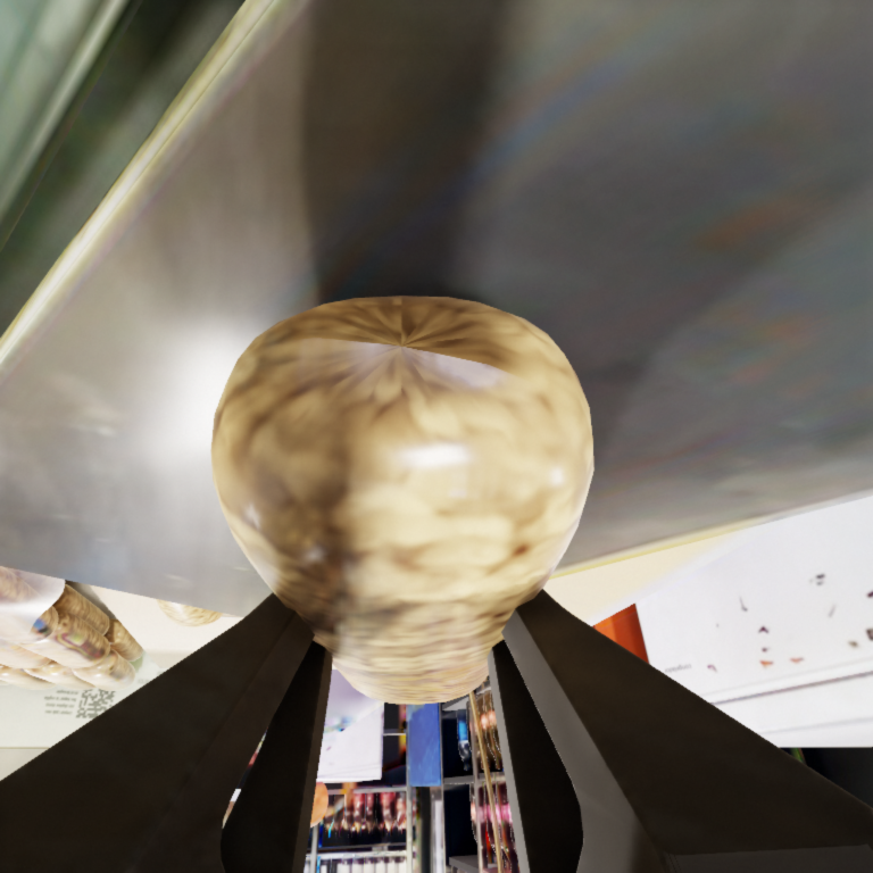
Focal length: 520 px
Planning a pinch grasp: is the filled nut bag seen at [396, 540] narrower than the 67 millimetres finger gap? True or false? true
